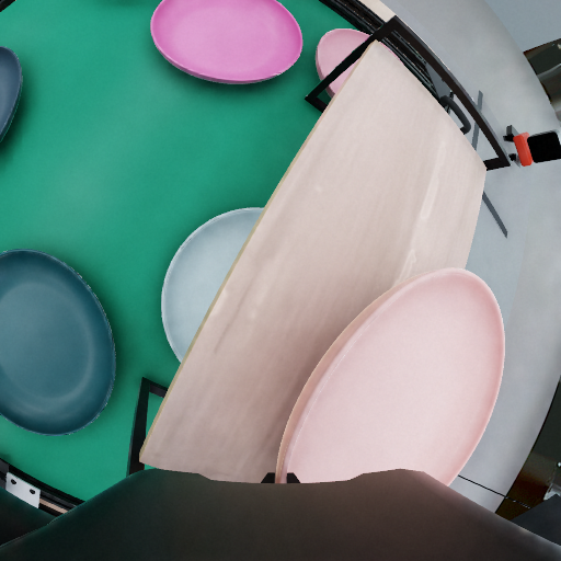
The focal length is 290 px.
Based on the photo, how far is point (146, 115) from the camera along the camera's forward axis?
0.256 metres

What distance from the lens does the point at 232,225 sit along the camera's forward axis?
11.35 inches

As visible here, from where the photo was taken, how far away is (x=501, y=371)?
174 mm

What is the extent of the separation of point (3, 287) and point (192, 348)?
0.820ft

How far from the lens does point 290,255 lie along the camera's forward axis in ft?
0.556

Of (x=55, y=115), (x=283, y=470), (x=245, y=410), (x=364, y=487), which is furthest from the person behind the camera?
(x=55, y=115)

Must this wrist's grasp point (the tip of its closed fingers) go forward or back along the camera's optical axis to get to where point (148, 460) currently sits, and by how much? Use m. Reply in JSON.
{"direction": "forward", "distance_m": 0.026}

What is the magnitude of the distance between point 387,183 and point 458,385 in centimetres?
16.9

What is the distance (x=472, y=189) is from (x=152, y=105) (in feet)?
1.189

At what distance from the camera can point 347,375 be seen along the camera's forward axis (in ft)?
0.465

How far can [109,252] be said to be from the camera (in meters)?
0.254

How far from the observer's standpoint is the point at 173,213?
278 millimetres

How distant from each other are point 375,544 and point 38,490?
441mm

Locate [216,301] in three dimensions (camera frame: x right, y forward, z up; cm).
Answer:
(-3.5, 15.5, -1.2)

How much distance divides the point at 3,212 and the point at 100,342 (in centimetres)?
18.7

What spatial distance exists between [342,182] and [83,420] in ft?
1.088

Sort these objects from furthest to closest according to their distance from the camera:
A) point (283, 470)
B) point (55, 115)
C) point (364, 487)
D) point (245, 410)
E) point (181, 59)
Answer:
1. point (181, 59)
2. point (55, 115)
3. point (245, 410)
4. point (283, 470)
5. point (364, 487)

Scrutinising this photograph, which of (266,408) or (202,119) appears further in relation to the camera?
(202,119)

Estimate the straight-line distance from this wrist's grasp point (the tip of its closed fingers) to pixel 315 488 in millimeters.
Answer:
116

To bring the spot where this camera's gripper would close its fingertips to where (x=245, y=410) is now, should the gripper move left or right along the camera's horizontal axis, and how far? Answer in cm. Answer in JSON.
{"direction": "left", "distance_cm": 2.1}

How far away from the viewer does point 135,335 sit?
0.883ft

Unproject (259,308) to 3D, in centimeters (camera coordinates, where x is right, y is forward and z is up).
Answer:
(-1.2, 16.4, -1.6)

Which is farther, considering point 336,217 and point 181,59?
point 181,59

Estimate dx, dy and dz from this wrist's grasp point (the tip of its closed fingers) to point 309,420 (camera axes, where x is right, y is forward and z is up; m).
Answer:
(0.015, 0.016, 0.027)

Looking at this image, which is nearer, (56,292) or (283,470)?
(283,470)

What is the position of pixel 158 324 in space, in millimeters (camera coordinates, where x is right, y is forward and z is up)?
(-128, 278, -47)

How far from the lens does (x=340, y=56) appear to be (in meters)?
0.337
